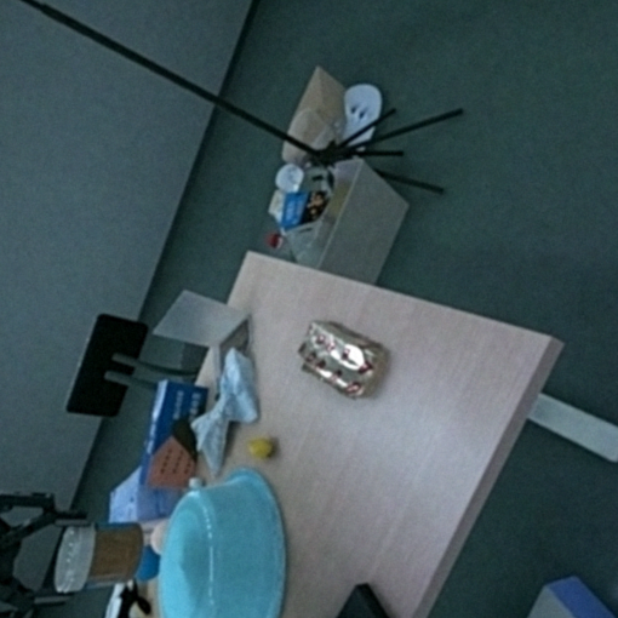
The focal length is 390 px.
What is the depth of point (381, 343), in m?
0.470
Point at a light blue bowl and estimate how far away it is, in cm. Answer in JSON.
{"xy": [199, 577], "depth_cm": 48.6}
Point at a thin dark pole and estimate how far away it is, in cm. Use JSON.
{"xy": [122, 51], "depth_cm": 114.2}
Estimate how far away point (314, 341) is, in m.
0.531
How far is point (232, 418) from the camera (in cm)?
66.3
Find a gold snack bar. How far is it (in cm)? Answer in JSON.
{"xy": [336, 365], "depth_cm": 48.1}
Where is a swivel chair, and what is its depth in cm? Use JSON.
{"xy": [95, 378], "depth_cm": 113.5}
